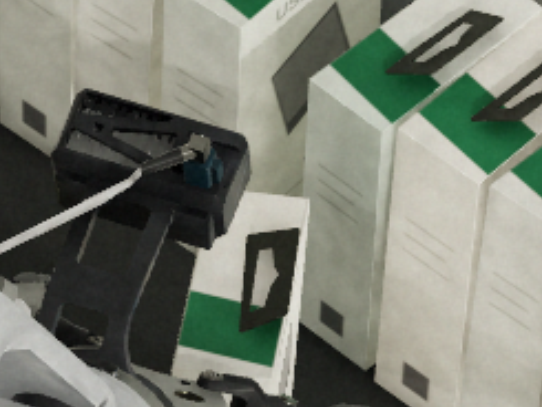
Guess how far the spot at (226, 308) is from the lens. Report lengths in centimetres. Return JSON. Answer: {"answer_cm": 219}
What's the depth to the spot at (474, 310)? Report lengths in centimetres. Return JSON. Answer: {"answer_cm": 229}
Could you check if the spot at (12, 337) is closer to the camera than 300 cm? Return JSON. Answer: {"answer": true}
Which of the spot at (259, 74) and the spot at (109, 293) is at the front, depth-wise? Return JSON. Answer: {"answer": "spot at (109, 293)"}
